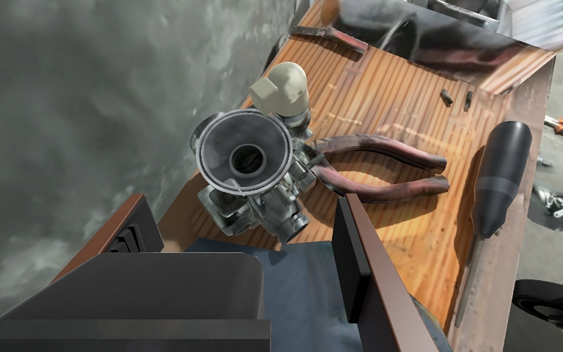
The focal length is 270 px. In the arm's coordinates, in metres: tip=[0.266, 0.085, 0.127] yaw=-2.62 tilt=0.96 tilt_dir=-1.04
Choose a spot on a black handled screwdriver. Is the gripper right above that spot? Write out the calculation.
Black handled screwdriver: at (512, 152)
Going straight down, the gripper lands at: (263, 249)
Offset right in the picture ~ 0.180 m
Offset up in the picture ~ 0.066 m
Picture right, in the arm's axes = (cos(yaw), sin(yaw)) = (cos(-2.62), sin(-2.62)) = (-0.867, -0.498)
Picture up, in the arm's axes = (-sin(yaw), cos(yaw)) = (0.498, -0.867)
Move = offset right * picture right + offset up * picture up = 0.180 * (-0.867, -0.498) + 0.066 * (0.498, -0.867) = (-0.123, -0.147) m
Goal = tip + move = (0.266, 0.085) + (-0.123, -0.147) = (0.143, -0.062) m
Distance to move = sqrt((-0.123)**2 + (-0.147)**2) = 0.192 m
Lined up (within 0.02 m)? 0.192 >= 0.02, so no
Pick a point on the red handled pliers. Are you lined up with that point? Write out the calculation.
Red handled pliers: at (333, 147)
Going straight down, the gripper lands at: (263, 249)
Offset right in the picture ~ 0.054 m
Offset up in the picture ~ 0.078 m
Picture right, in the arm's axes = (cos(yaw), sin(yaw)) = (cos(-2.62), sin(-2.62)) = (-0.867, -0.498)
Picture up, in the arm's axes = (-sin(yaw), cos(yaw)) = (0.498, -0.867)
Move = offset right * picture right + offset up * picture up = 0.054 * (-0.867, -0.498) + 0.078 * (0.498, -0.867) = (-0.008, -0.095) m
Goal = tip + move = (0.266, 0.085) + (-0.008, -0.095) = (0.258, -0.010) m
Distance to move = sqrt((-0.008)**2 + (-0.095)**2) = 0.095 m
Lined up (within 0.02 m)? 0.095 >= 0.02, so no
